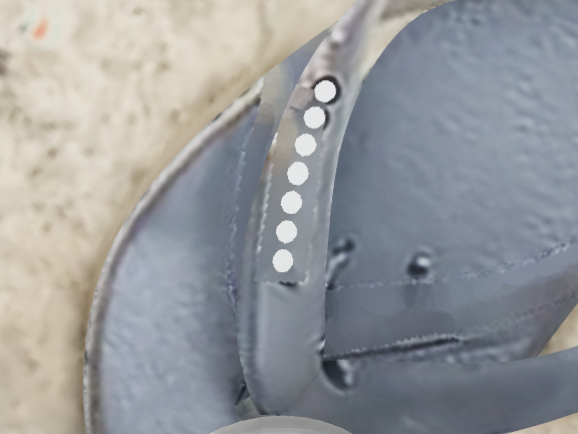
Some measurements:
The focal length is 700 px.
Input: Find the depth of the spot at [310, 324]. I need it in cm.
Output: 15.0 centimeters
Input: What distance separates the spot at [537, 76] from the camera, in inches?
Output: 7.2 inches
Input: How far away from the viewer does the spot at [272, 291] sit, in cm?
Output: 14.8 centimeters
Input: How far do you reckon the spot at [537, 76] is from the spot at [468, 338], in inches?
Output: 2.8 inches
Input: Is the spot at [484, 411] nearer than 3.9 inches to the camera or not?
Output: no
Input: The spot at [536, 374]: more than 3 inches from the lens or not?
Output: yes
